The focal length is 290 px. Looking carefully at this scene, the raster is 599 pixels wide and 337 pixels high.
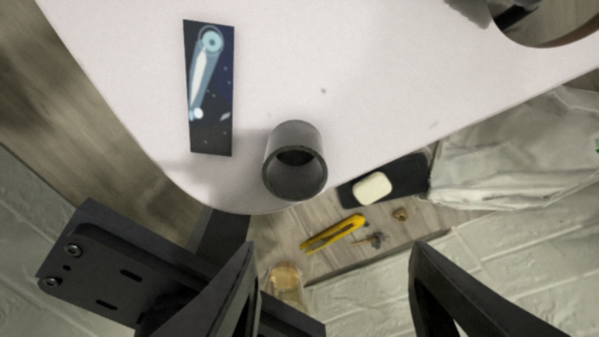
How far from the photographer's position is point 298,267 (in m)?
0.597

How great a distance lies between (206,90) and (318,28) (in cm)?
6.7

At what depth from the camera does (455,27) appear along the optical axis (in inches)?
5.77

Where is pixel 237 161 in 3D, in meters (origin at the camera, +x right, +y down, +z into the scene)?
(-0.039, -0.005, 0.184)

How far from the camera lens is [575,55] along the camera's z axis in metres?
0.154

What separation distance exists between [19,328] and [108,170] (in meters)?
0.232

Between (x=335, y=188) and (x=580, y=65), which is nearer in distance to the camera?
(x=580, y=65)

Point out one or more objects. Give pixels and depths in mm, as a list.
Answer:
- yellow utility knife [353, 225]: 523 mm
- short grey pipe ring [304, 181]: 167 mm
- dark rectangular strip [215, 83]: 157 mm
- white earbud case [376, 185]: 464 mm
- clear plastic drink cup [283, 283]: 522 mm

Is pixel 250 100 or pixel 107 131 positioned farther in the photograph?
pixel 107 131

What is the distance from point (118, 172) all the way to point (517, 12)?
588 millimetres

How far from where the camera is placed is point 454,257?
49.6 cm

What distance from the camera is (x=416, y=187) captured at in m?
0.491

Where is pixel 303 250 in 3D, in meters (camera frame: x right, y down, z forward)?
(0.008, 0.161, 0.574)

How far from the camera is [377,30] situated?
0.482 ft

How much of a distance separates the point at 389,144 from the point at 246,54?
3.82 inches

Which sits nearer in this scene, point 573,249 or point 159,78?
point 159,78

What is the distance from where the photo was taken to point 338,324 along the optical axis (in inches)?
20.09

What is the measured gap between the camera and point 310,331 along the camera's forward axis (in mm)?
242
